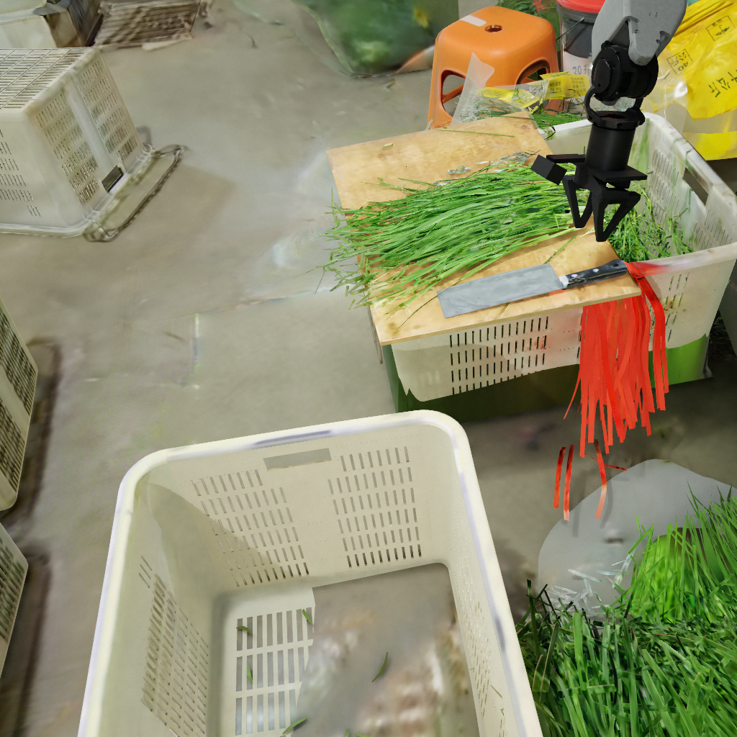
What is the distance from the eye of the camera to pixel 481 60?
1.946 m

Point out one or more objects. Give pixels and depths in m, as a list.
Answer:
- empty white crate (159, 536): 1.070 m
- steel cleaver (499, 293): 1.154 m

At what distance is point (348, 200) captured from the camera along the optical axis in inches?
55.17

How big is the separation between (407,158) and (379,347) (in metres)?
0.430

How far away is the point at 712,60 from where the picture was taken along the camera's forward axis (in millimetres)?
1658

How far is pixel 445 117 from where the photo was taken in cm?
214.2

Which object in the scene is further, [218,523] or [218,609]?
[218,609]

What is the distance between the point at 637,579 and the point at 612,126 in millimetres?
644

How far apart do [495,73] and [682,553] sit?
131.4 centimetres

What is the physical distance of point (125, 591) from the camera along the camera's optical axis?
925mm

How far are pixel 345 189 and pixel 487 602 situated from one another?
84.7cm

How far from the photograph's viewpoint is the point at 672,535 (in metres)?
1.167

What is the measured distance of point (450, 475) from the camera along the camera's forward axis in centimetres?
108.0

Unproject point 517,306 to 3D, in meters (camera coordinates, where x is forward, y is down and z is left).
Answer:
(1.135, -0.092, -0.220)

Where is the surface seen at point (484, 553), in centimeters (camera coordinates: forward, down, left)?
(88.4, 21.3, -13.3)

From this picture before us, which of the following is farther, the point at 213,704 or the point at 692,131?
the point at 692,131

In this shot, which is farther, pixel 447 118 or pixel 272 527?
pixel 447 118

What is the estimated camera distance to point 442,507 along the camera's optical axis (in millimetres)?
1156
